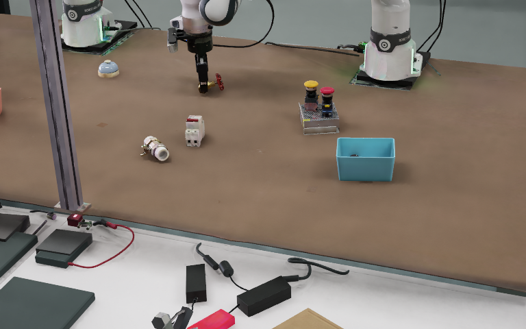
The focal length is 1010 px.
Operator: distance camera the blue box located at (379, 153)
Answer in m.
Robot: Maybe 2.57 meters.
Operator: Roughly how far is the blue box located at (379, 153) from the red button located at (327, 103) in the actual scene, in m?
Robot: About 0.24 meters.
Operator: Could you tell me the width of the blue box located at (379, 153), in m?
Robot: Maybe 0.14 meters.
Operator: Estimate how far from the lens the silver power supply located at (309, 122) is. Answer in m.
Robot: I'd say 2.73 meters.
